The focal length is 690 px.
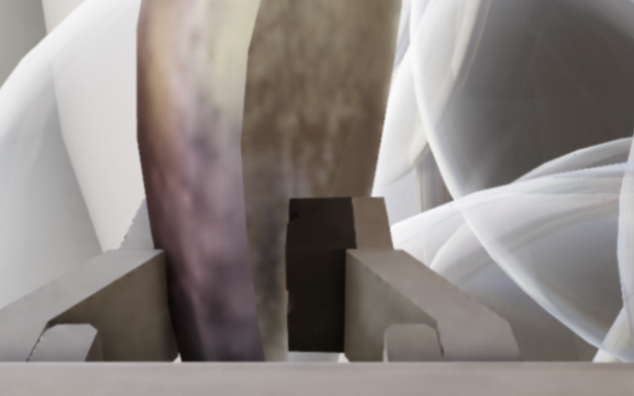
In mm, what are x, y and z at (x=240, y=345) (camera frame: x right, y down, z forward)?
(-10, 20, 95)

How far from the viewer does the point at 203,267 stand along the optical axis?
0.09 m

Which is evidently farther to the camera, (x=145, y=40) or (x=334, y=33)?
(x=334, y=33)

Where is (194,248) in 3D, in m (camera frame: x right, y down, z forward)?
(-0.016, 0.006, 0.088)

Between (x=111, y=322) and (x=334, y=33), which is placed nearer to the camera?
(x=111, y=322)

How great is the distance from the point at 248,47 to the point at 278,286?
4.5 cm

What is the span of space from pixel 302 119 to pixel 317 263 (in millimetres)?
45

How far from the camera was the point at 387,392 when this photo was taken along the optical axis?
0.06 m

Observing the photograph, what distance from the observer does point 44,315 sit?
77 millimetres

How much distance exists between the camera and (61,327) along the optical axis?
0.07m

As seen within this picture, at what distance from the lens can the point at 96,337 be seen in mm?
74

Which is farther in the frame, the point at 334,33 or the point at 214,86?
the point at 334,33

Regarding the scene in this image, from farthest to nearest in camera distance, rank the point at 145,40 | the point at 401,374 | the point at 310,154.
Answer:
the point at 310,154
the point at 145,40
the point at 401,374

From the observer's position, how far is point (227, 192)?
3.41 inches

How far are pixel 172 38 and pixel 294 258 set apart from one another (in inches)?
1.27

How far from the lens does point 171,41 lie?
0.08 m

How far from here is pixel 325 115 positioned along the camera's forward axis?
6.16 inches

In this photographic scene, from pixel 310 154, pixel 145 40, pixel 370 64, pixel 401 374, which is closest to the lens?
pixel 401 374

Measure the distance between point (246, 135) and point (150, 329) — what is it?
29 mm

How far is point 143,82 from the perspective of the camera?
0.08m

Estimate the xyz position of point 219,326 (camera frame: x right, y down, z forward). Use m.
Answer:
(-0.013, 0.017, 0.093)

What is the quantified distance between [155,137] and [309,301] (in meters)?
0.03
